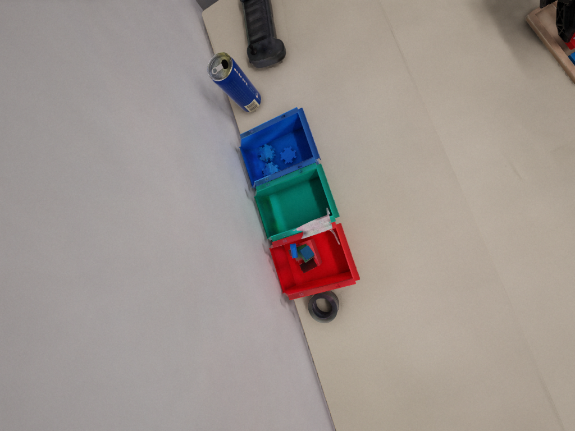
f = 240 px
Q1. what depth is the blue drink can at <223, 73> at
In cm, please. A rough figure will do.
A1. 46

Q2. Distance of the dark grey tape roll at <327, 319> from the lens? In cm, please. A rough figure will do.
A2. 50

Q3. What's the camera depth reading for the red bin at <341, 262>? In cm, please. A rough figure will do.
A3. 53

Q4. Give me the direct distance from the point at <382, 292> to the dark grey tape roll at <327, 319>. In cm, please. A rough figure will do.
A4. 13

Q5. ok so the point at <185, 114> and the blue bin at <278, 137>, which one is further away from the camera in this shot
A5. blue bin at <278, 137>

